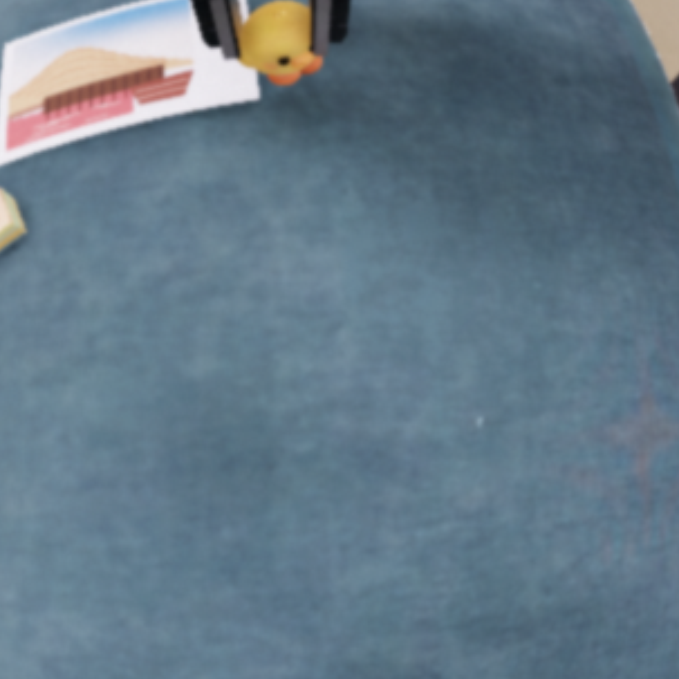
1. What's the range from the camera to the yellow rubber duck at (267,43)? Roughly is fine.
17 centimetres.
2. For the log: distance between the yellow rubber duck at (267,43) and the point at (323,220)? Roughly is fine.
8 centimetres.
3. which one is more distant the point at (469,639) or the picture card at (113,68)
The picture card at (113,68).
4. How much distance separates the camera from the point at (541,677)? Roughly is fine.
19 centimetres.
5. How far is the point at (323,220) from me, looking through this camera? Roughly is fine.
22 centimetres.
